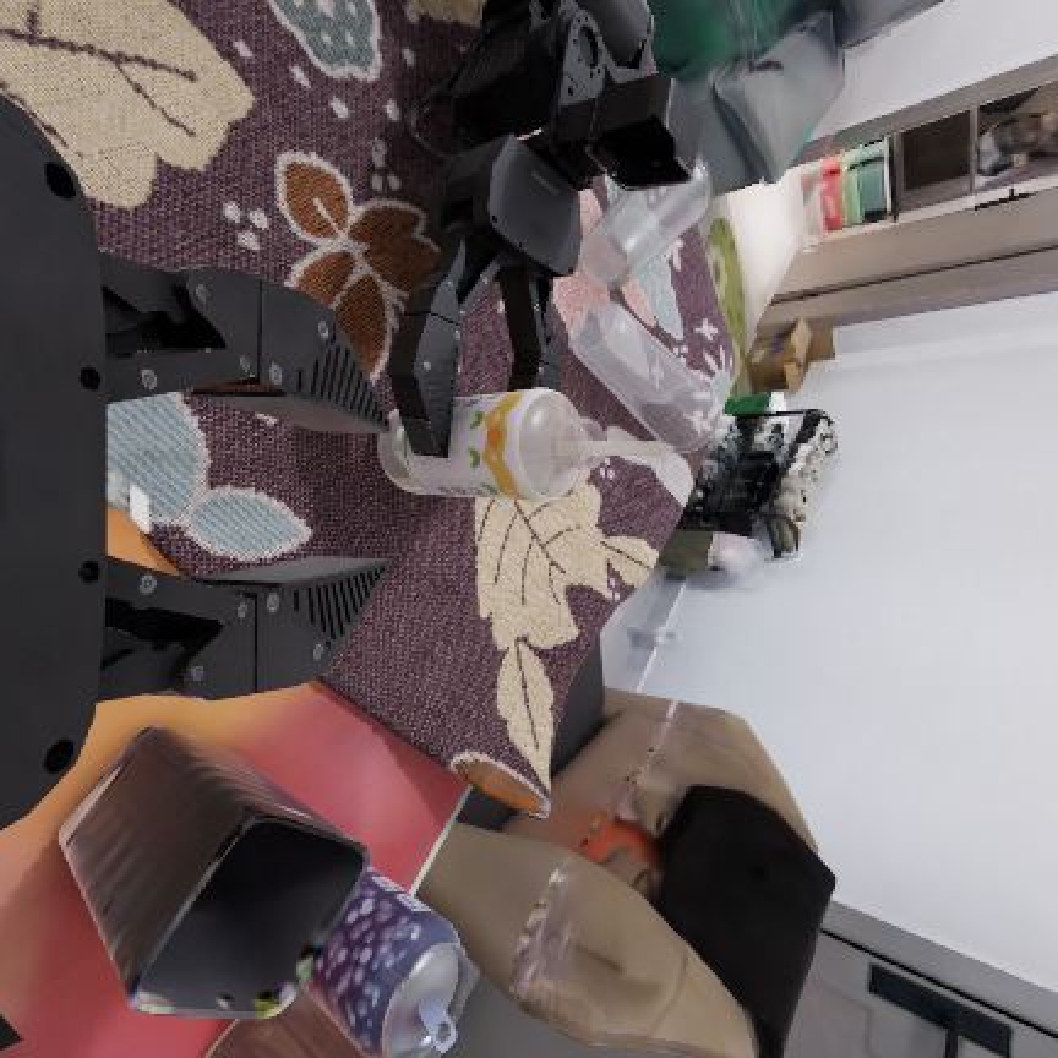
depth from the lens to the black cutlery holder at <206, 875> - 19.2 centimetres
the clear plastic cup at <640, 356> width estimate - 6.9 centimetres
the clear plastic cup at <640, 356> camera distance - 51.8 centimetres
